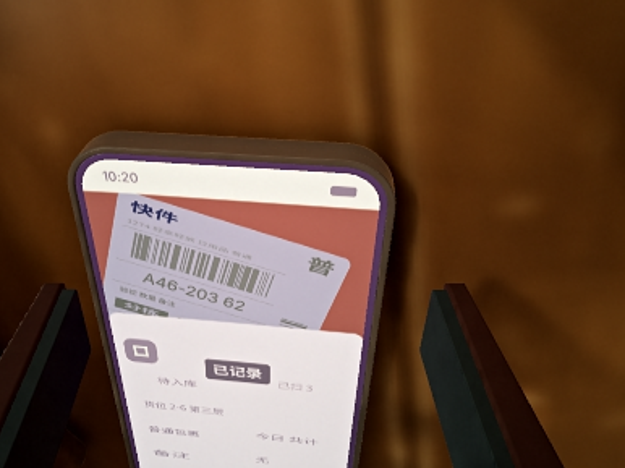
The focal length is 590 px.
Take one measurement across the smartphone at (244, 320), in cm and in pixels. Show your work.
True size ~ 7.8 cm
Opposite edges: (97, 320), (378, 320)
Size in pixels = 378 - 97 = 281 px
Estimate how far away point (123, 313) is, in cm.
16.4
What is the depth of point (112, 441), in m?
0.22
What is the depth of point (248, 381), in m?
0.17
